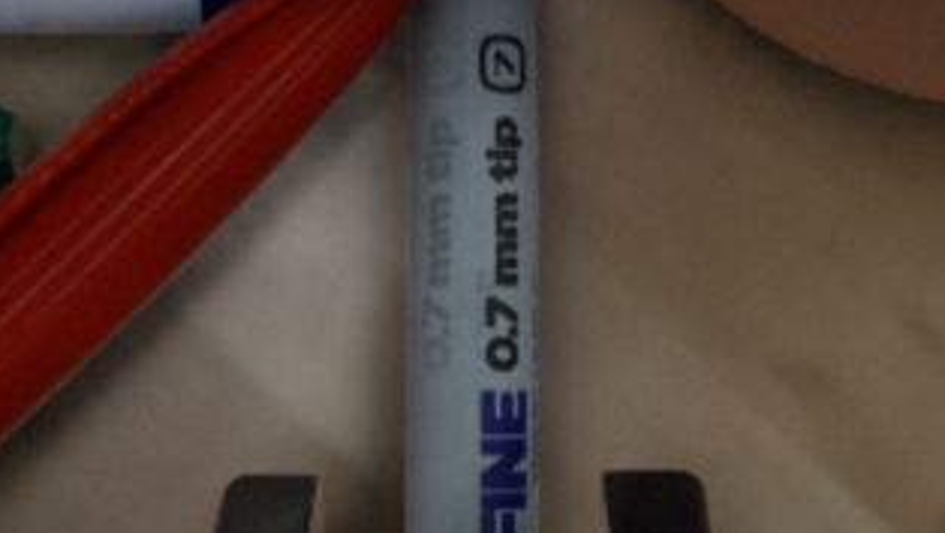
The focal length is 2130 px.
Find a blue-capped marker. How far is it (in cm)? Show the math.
Position in the image: (452, 311)
Opposite edges: (406, 274), (537, 275)
Span in the image = √((537 - 406)² + (275 - 274)²) = 131 px
Real span ≈ 1.0 cm
Distance from the camera = focal length × real span / span in the image = 2130 × 1.0 / 131 = 16.3 cm
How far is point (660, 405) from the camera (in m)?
0.18
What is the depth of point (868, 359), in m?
0.18
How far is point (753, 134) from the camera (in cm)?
17.7
